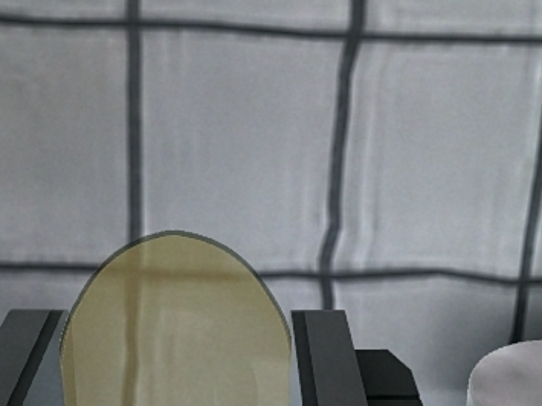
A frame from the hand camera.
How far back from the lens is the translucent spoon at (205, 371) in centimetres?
12.4 cm.

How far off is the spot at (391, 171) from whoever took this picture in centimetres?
18.1 cm.

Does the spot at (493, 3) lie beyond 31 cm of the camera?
No.

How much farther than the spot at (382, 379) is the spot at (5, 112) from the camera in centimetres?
6.1 cm.

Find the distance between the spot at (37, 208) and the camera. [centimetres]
17.8 cm.

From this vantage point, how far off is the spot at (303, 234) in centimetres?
18.3 cm.

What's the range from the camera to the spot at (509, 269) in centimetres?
19.1 cm.

